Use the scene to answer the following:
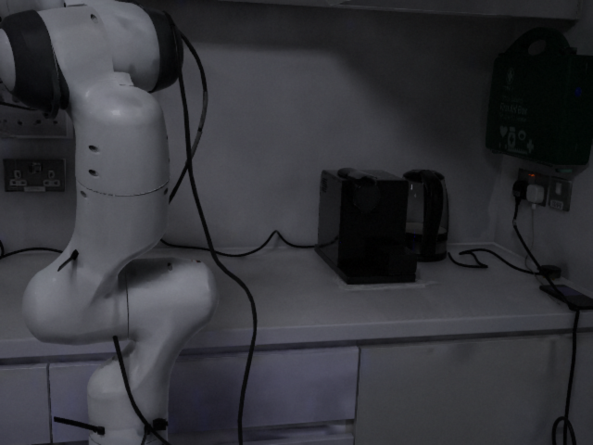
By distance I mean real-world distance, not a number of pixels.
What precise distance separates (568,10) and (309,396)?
1.095 m

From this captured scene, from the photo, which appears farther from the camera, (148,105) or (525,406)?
(525,406)

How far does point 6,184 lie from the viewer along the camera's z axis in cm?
163.9

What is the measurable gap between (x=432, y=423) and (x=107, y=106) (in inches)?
40.28

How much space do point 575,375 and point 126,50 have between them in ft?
3.979

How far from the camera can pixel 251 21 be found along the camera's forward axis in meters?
1.678

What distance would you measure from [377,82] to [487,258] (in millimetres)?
581

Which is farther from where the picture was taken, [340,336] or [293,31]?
[293,31]

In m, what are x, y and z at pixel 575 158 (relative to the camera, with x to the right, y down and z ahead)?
(0.657, -0.149, 1.512)

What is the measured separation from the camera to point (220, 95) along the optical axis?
5.591ft

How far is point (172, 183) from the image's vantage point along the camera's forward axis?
1.730 metres

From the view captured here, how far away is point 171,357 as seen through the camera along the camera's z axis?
874 mm

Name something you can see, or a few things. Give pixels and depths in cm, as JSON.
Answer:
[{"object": "double wall socket", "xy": [17, 175], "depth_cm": 163.9}, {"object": "black coffee machine", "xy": [360, 247], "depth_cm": 159.4}]

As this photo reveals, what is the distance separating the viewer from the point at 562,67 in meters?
1.473

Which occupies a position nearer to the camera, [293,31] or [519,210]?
[293,31]

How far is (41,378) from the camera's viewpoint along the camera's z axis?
3.896ft

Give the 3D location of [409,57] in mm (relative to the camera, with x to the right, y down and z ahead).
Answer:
(313, -458, 1789)

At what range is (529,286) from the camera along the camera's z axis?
1.570 meters
